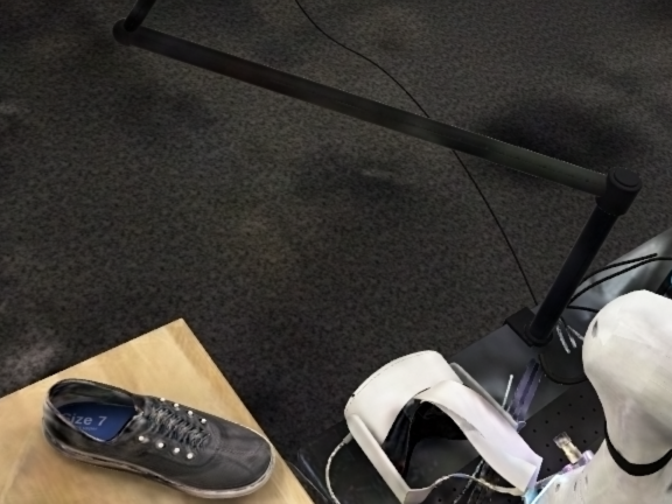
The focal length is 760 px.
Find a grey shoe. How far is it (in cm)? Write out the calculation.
Location: (224, 455)
Edge pixels: (43, 406), (270, 475)
Span in the image = √((270 − 43)² + (475 − 406)²) = 237 px
Actual span ≈ 22.9 cm
Depth = focal length × actual span / span in the image = 760 × 22.9 / 237 = 73.4 cm
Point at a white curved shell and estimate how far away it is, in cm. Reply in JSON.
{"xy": [456, 407], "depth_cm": 89.2}
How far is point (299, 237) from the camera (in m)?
2.214
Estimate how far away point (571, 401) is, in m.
1.073
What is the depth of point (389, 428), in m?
0.917
